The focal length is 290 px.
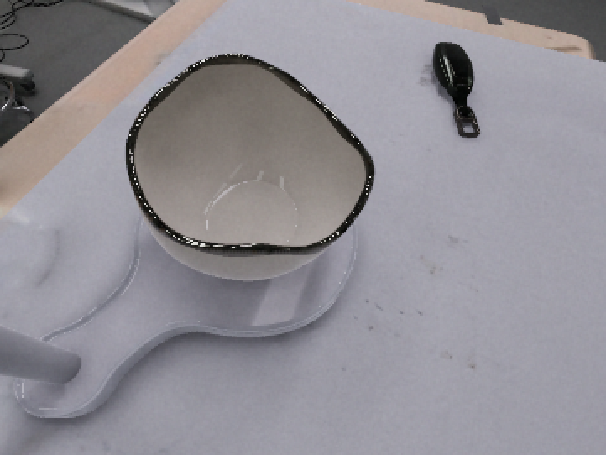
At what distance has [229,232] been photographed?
21.0 cm

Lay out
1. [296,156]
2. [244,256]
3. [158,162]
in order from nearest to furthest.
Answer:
[244,256], [158,162], [296,156]

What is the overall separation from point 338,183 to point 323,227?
0.032m

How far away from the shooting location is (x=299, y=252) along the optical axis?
0.452ft

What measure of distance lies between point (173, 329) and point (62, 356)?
59 mm

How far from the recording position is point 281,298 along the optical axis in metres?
0.195

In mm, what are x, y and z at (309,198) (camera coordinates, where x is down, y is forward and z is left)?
(-21, 225, -3)

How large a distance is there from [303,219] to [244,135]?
0.259 ft

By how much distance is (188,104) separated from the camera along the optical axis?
0.190m

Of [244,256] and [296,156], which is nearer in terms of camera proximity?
[244,256]

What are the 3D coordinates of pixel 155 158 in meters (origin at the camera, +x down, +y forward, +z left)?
(-0.044, 0.179, 0.094)

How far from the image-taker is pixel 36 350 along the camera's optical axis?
0.368ft

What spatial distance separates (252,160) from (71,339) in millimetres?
178

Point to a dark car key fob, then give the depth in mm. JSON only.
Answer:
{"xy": [462, 79], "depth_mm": 379}

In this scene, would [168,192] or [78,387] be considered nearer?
[78,387]

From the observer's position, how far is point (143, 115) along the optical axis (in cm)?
15.4

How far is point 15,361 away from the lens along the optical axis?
0.102 meters

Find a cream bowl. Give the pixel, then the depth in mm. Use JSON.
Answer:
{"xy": [215, 135], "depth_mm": 218}

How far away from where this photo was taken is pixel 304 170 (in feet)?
0.755
